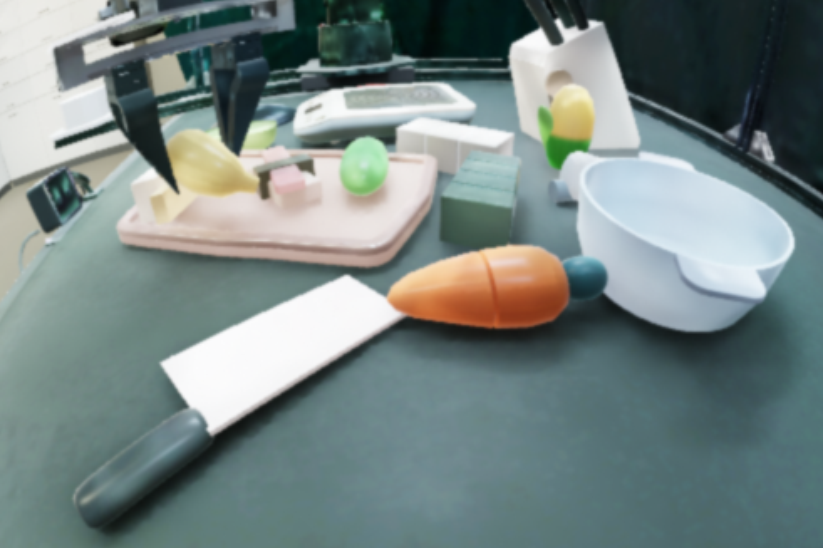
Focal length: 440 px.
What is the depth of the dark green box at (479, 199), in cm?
24.4
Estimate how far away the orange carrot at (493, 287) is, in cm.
19.7
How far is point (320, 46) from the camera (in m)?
0.628
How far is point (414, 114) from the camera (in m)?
0.388
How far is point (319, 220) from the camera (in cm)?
26.1
